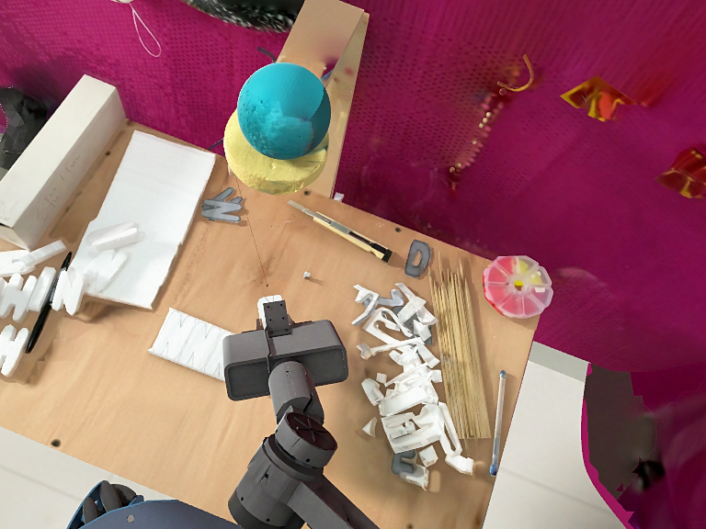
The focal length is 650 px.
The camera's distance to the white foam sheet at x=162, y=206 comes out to 37.8 in.
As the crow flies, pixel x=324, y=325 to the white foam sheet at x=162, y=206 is 13.4 in.
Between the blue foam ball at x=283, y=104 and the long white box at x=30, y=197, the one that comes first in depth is the blue foam ball.
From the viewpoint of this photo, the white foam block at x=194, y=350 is 34.6 in away.
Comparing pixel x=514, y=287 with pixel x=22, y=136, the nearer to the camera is pixel x=514, y=287.
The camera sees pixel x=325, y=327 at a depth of 30.8 in.
